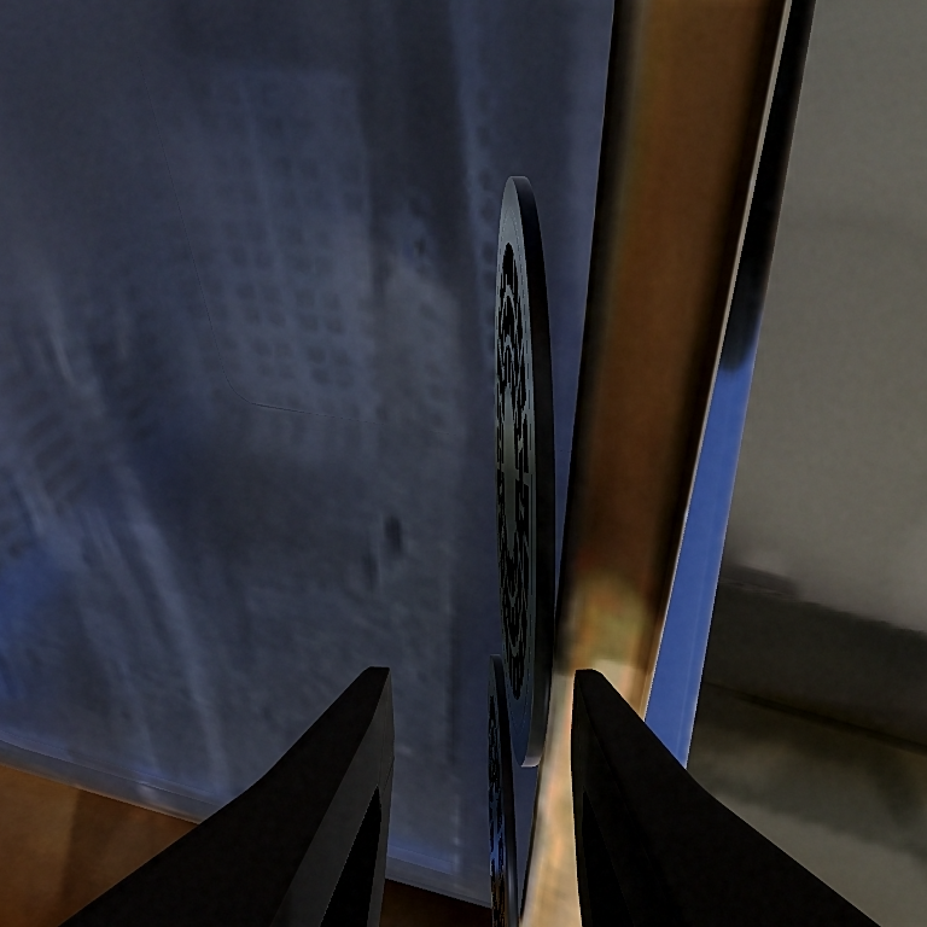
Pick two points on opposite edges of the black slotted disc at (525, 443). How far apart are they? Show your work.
Physical span ≈ 8.8 cm
Endpoints: (525, 176), (525, 766)
Apparent span = 766 − 176 = 590 px
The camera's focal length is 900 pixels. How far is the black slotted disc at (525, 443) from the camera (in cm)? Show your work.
Depth = focal length × physical span / apparent span = 900 × 8.8 / 590 = 13.4 cm
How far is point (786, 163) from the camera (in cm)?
16.6
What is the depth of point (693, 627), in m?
0.239
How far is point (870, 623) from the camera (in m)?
0.547
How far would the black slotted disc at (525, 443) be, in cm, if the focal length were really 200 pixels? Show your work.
Depth = focal length × physical span / apparent span = 200 × 8.8 / 590 = 3.0 cm
